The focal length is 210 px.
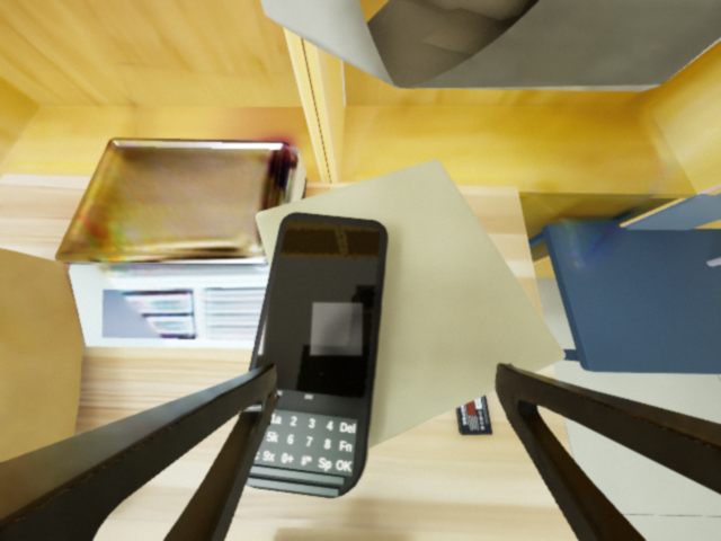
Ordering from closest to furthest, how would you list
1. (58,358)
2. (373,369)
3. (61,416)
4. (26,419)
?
(373,369) → (26,419) → (61,416) → (58,358)

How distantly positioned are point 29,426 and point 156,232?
299 mm

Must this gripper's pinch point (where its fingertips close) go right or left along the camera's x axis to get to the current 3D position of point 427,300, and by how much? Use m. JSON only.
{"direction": "right", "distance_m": 0.039}

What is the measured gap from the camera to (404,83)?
1.4 centimetres

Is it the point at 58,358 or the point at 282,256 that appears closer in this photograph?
the point at 282,256

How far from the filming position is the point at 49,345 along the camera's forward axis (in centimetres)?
33.3

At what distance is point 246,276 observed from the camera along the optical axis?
315mm

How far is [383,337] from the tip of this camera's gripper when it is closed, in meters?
0.06

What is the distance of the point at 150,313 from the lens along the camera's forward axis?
12.72 inches

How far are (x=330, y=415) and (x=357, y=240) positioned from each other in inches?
3.93

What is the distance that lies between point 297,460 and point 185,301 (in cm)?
32.3

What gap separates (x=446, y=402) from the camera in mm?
134

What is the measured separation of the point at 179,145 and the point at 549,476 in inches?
21.91

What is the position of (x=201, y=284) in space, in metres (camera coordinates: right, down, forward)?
(-0.241, 0.021, 0.317)

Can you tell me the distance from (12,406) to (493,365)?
0.57 metres

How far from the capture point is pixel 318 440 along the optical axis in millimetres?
107

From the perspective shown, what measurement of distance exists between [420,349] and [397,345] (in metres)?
0.02

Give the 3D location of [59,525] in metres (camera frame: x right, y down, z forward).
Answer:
(-0.037, 0.031, 0.026)

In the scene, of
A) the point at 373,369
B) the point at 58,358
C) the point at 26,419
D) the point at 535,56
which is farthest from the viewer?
the point at 58,358

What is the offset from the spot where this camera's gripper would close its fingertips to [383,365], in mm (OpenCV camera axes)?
(5, 18, 52)

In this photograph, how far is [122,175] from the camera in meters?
0.35

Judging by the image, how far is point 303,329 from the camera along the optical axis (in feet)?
0.40

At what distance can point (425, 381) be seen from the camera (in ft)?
0.45

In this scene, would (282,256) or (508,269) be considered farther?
(508,269)

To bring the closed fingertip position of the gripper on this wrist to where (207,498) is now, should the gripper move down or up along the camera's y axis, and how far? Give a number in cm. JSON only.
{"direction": "down", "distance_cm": 1.6}

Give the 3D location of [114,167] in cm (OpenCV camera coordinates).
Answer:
(-41.6, -17.4, 35.5)

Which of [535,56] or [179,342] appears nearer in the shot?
[535,56]
